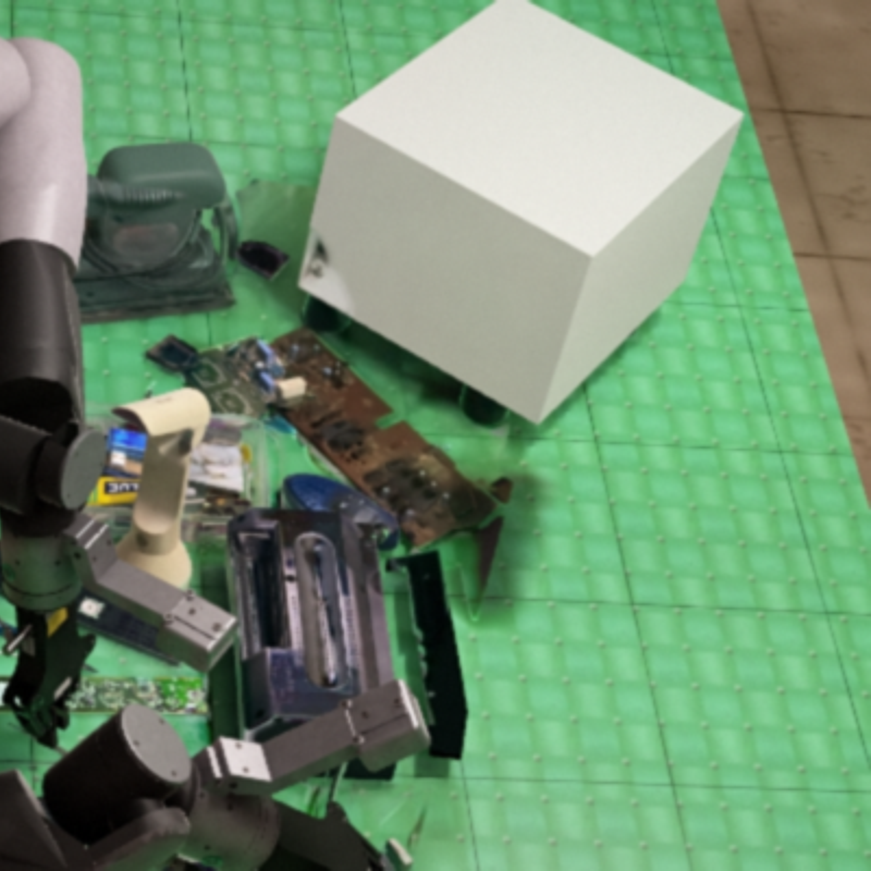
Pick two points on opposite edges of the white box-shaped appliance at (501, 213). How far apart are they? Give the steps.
Physical size: about 32.2 cm
Opposite edges: (426, 359), (594, 35)
Size in the image = sqrt((594 - 426)^2 + (359 - 35)^2) = 365 px
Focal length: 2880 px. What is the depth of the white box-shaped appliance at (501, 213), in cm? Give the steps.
Distance from the camera = focal length * physical size / size in the image = 2880 * 32.2 / 365 = 254.1 cm
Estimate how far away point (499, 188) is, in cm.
234.8
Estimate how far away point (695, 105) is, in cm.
246.2
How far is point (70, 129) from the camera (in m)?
2.13
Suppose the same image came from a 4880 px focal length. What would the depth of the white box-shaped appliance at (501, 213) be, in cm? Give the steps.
Distance from the camera = focal length * physical size / size in the image = 4880 * 32.2 / 365 = 430.5 cm
